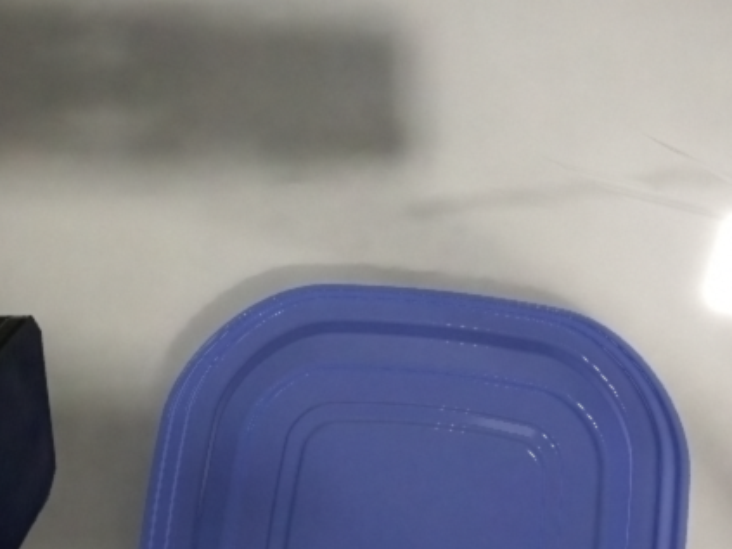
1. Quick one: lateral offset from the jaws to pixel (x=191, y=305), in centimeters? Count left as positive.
5.0
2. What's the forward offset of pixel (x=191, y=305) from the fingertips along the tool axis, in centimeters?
7.5
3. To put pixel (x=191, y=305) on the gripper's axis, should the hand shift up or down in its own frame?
down
